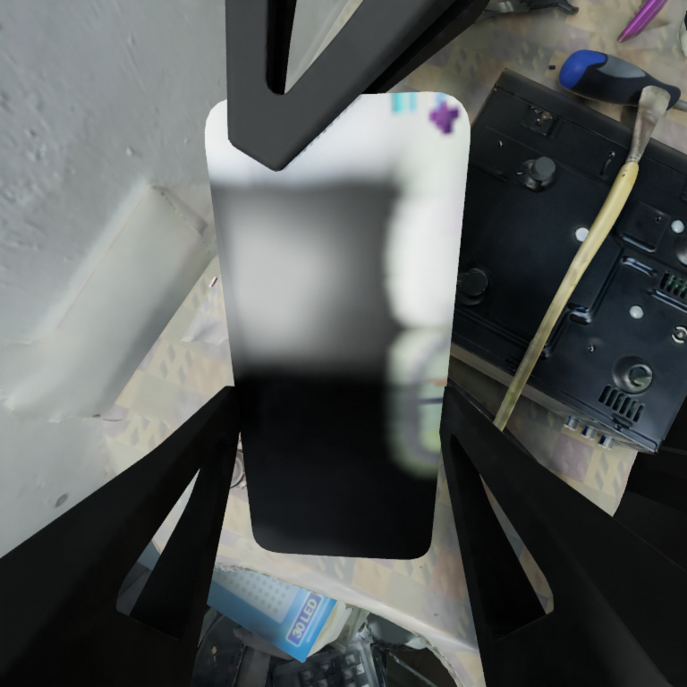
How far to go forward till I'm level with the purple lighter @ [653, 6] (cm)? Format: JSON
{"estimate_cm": 29.3}
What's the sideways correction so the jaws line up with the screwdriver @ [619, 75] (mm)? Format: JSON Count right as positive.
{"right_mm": 215}
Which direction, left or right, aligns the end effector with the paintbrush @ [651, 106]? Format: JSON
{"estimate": "right"}
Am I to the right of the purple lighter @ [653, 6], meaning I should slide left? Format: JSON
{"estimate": false}
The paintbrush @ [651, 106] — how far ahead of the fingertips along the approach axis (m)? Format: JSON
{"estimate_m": 0.214}
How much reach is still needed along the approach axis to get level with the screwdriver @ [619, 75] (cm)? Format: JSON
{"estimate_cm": 25.3}
